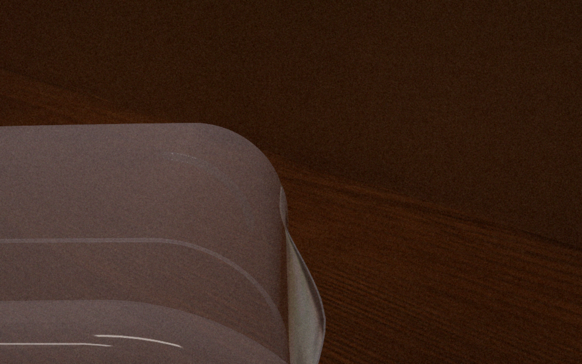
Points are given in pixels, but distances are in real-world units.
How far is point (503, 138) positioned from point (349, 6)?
4.23 inches

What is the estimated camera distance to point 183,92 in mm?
453

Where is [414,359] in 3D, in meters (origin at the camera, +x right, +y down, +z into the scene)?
(0.047, 0.068, 0.238)

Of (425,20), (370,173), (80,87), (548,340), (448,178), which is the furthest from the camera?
(80,87)

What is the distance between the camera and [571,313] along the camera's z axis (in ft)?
0.847

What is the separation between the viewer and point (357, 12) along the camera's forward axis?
1.090 ft

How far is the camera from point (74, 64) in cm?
53.8

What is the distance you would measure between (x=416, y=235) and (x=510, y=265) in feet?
0.157

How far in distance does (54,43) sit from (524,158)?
16.57 inches

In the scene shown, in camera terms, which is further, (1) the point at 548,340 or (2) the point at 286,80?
(2) the point at 286,80

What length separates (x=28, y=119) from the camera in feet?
1.618

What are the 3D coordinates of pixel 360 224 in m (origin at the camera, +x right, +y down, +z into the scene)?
(0.037, 0.022, 0.329)

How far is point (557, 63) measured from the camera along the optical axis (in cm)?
27.6

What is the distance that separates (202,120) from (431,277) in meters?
0.229

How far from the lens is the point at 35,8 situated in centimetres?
54.7

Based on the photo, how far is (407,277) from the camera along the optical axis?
0.285 meters

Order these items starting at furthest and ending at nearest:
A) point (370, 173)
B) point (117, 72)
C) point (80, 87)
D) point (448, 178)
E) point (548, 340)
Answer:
point (80, 87) > point (117, 72) > point (370, 173) > point (448, 178) > point (548, 340)

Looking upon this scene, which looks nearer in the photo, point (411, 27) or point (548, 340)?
point (548, 340)

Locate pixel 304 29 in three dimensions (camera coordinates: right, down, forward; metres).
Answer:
(0.008, -0.089, 0.359)

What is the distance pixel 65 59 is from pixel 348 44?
12.15 inches

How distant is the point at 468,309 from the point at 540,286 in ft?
0.126

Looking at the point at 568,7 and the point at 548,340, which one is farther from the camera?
the point at 568,7

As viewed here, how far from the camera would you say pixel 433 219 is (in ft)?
1.083
